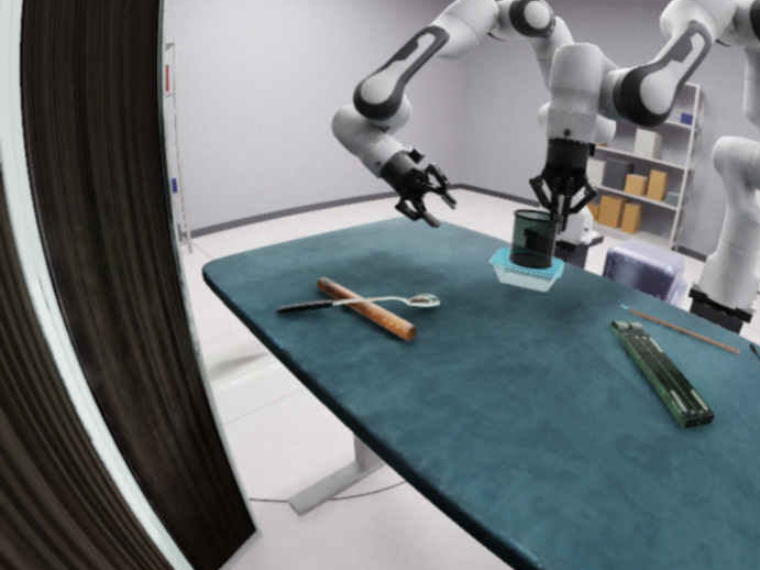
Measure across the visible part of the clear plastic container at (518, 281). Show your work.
Actual span ≈ 10.9 cm
Edge pixels: (497, 274), (550, 286)
Span in the image = √((550 - 497)² + (286 - 274)²) = 54 px
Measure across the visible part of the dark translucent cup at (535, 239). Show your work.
Actual span ≈ 8.0 cm
Edge pixels: (512, 236), (555, 242)
Span in the image = √((555 - 512)² + (242 - 236)²) = 43 px
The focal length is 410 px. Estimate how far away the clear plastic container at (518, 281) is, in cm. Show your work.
Distance = focal length × actual span / span in the image = 410 × 10.9 / 54 = 82.8 cm
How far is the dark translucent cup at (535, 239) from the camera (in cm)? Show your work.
Distance = focal length × actual span / span in the image = 410 × 8.0 / 43 = 76.3 cm
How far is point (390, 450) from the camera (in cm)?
42.3
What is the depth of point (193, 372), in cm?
72.5
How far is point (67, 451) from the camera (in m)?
0.35
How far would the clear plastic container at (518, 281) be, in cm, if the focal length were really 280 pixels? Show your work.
Distance = focal length × actual span / span in the image = 280 × 10.9 / 54 = 56.5 cm
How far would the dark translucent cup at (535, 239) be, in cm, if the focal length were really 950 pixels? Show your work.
Distance = focal length × actual span / span in the image = 950 × 8.0 / 43 = 176.7 cm
